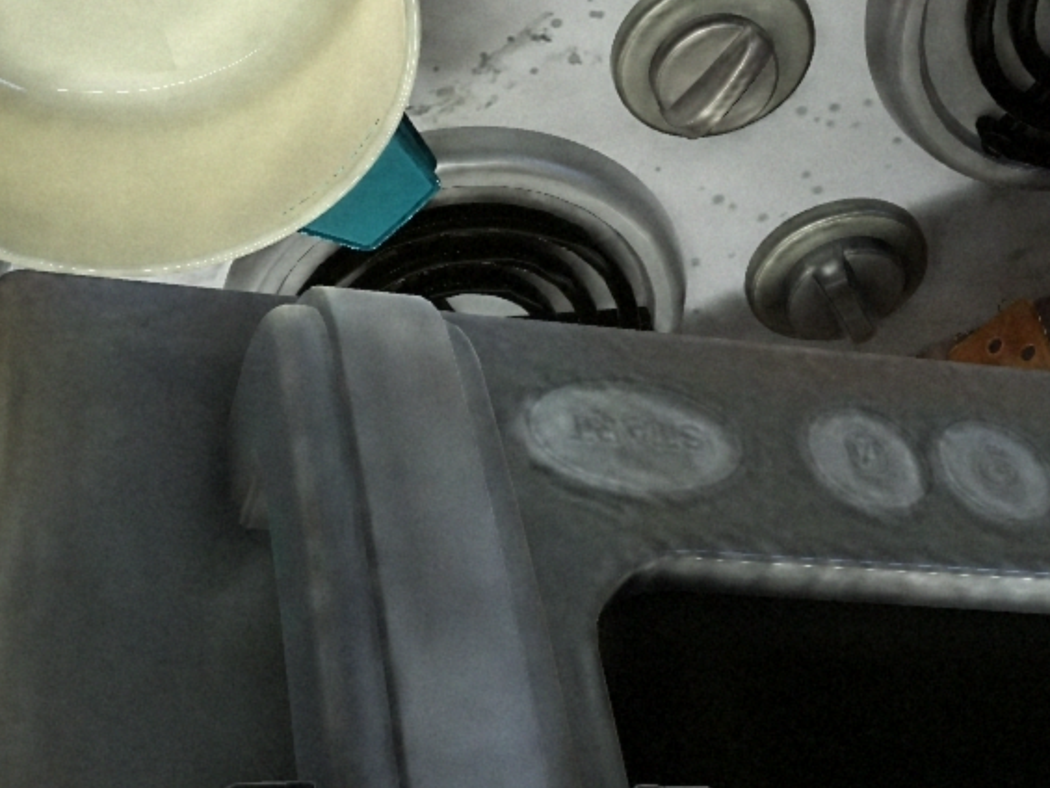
the stove knob located at x=850, y=277 width: 35mm.
